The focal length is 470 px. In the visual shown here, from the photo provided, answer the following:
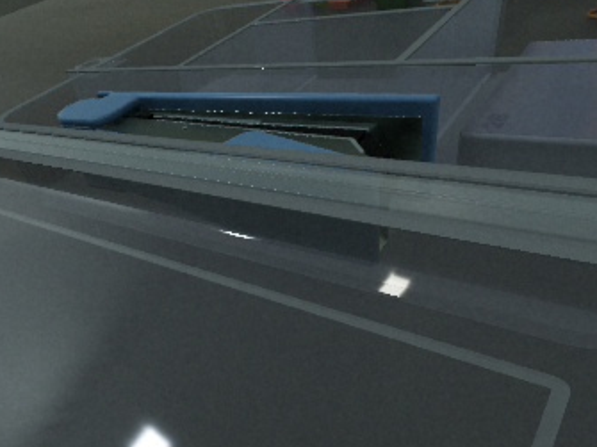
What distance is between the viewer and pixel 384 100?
0.302 feet

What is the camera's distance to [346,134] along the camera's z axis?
9.0cm

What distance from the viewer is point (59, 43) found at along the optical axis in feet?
1.094

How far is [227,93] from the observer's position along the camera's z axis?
10.8cm

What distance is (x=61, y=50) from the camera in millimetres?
311
